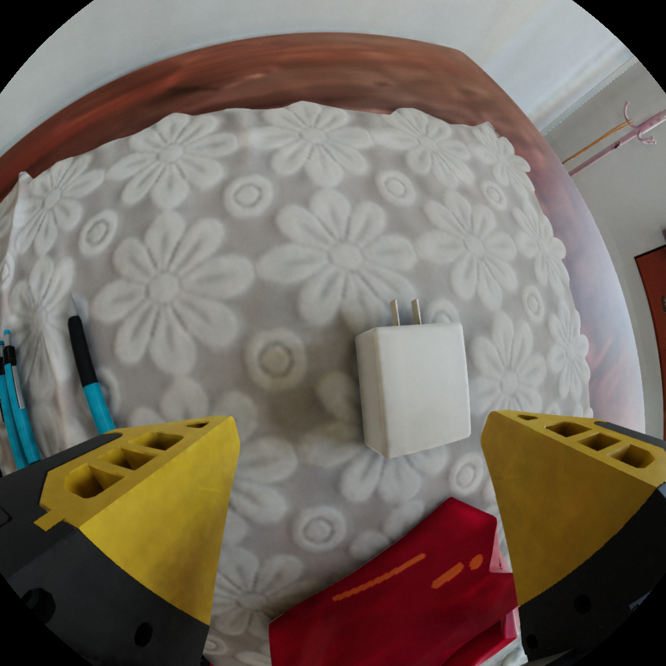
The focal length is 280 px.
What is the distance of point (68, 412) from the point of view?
10.4cm

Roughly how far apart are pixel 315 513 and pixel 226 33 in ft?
1.428

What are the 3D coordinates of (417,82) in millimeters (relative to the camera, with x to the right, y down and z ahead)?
(89, -263, 204)

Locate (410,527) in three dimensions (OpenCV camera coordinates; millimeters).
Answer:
(47, 118, 140)

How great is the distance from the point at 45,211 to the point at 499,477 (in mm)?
294

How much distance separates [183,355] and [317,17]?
393 mm

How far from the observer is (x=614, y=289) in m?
0.237

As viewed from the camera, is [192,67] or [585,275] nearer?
[192,67]

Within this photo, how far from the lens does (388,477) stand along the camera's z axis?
14.2cm

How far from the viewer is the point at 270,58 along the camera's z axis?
171 mm

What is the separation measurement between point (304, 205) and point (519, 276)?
16.9 cm

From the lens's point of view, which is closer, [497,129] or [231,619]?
[231,619]

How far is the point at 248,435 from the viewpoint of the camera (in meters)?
0.130

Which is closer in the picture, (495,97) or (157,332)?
(157,332)

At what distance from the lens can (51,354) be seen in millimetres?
105

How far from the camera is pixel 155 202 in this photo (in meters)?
0.134

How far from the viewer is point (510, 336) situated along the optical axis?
0.173 m
